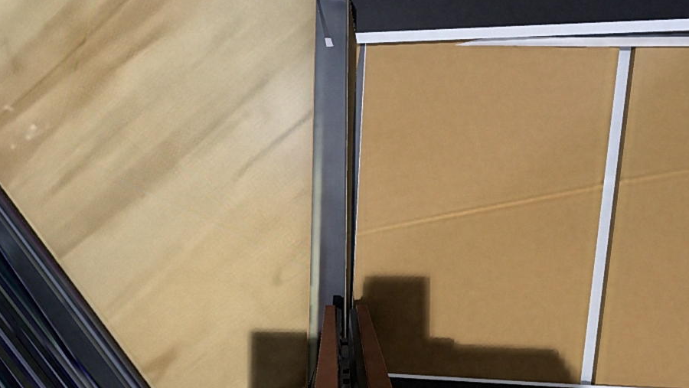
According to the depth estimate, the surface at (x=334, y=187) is 11.5 centimetres from the camera.
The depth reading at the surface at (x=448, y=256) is 11.5 centimetres.
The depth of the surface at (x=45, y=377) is 11.2 centimetres.
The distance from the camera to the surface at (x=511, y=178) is 11.2 centimetres.
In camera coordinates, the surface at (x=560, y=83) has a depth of 10.9 centimetres.
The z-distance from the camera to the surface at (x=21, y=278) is 12.0 centimetres.
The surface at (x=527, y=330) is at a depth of 11.8 centimetres.
